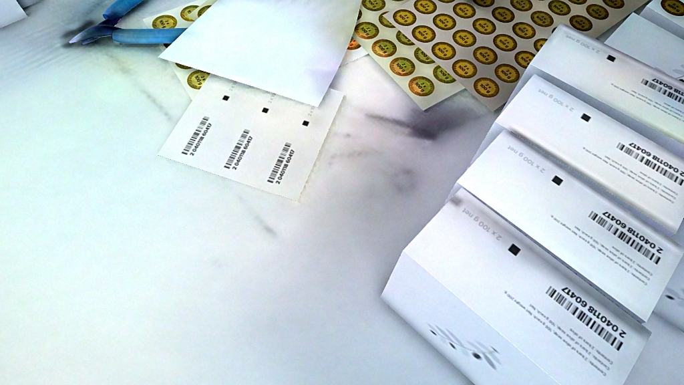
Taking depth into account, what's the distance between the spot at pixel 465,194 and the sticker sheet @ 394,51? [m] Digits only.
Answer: 0.201
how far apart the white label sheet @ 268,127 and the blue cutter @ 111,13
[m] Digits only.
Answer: 0.181
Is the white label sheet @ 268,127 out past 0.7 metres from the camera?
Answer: Nope.
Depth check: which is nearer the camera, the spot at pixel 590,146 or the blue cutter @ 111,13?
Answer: spot at pixel 590,146
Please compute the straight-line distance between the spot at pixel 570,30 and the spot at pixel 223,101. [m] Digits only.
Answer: 0.249
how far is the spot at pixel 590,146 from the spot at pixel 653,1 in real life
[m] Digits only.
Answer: 0.217
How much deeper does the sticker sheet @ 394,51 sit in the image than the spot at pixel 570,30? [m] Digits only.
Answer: 0.100
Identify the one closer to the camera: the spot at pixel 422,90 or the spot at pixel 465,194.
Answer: spot at pixel 465,194
